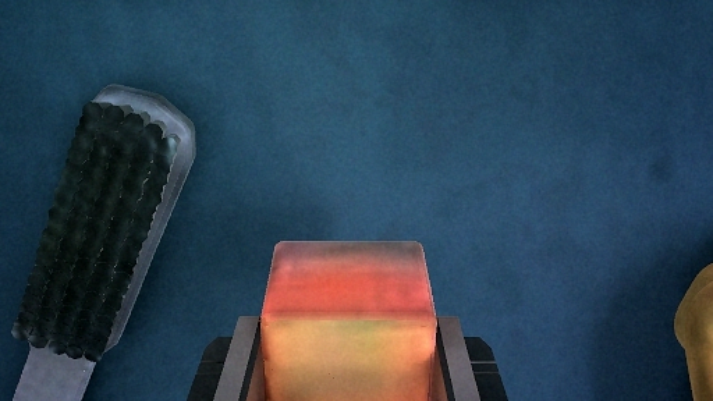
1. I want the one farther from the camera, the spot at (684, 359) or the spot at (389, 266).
the spot at (684, 359)
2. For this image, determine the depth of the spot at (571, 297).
approximately 28.7 centimeters
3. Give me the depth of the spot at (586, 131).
approximately 26.3 centimeters
